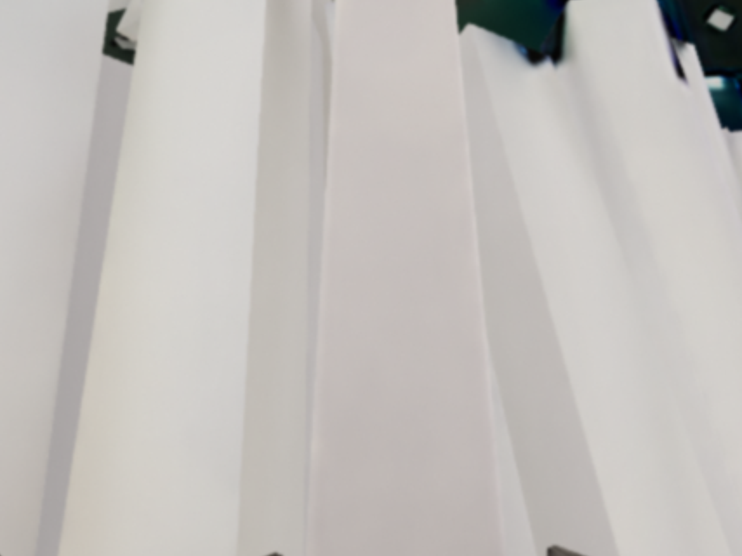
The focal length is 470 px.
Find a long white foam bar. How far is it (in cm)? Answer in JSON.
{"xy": [435, 551], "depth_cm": 11.8}
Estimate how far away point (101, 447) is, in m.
0.16
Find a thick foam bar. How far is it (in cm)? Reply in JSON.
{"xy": [139, 494], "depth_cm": 15.1}
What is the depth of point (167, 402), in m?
0.16
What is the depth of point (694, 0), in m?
1.02
